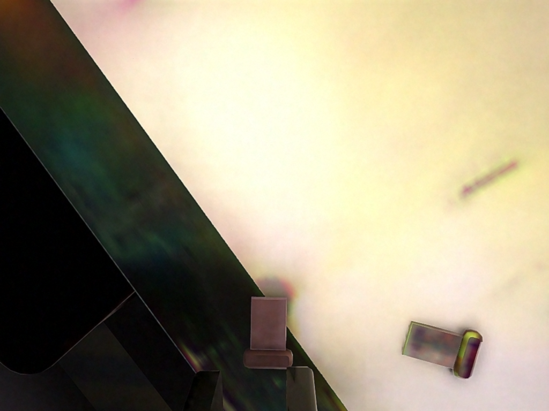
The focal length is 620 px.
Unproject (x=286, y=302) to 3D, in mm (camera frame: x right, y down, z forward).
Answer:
(3, 27, 174)

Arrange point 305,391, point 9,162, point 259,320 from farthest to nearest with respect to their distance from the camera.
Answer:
point 9,162 → point 259,320 → point 305,391

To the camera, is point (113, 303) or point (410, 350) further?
point (113, 303)

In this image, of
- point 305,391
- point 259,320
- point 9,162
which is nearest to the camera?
point 305,391

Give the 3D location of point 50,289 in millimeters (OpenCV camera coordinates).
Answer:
(-210, 79, 584)

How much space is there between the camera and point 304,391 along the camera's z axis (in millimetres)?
143

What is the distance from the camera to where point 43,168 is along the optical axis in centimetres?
56.6

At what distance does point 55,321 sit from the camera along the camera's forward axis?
0.589 meters

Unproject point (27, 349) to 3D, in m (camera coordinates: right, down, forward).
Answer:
(-0.236, 0.138, 0.594)

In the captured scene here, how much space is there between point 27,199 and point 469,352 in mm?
489

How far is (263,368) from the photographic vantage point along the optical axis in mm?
175

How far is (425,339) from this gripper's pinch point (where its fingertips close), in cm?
5.1

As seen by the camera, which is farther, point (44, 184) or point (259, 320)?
point (44, 184)

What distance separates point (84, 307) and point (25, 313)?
5.7 cm

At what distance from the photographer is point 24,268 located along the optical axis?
581mm

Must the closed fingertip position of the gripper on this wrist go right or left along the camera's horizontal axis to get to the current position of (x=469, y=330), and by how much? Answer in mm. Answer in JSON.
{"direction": "right", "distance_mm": 60}

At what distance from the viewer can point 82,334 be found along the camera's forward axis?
594mm

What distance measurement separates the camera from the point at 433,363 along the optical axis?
0.175m

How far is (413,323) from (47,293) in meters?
0.484

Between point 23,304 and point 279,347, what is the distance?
47.9 cm

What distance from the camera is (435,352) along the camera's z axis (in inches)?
6.88

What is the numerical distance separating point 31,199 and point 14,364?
0.162 metres

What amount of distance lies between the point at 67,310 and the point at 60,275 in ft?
0.113

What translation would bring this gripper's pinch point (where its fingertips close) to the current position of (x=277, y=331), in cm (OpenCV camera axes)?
(0.6, -1.7, 1.3)

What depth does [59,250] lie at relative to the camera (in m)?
0.578

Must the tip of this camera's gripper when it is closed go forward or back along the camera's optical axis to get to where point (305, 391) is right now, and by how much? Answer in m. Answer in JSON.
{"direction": "back", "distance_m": 0.018}
